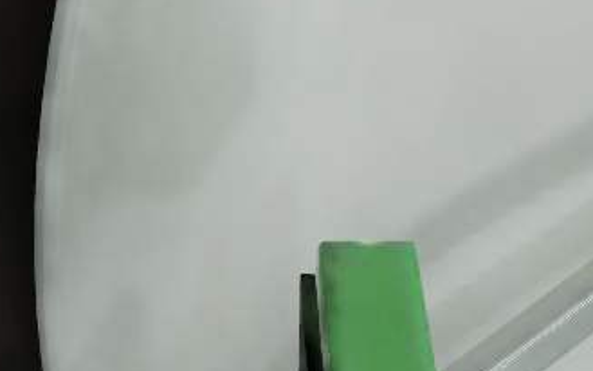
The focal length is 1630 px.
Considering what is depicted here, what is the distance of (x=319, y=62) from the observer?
0.149m

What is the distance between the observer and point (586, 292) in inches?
7.03

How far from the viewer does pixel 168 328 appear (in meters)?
0.146

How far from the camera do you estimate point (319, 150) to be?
0.157m

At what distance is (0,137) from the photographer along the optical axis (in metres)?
0.143

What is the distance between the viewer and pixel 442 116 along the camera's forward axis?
17.0cm

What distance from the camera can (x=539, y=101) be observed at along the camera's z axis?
0.180 metres

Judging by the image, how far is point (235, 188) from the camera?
14.7cm

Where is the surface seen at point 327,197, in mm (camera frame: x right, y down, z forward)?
(3, 1, 163)

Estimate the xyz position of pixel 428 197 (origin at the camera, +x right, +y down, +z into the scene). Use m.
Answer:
(0.014, 0.001, 0.177)

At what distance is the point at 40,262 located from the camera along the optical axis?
0.123m
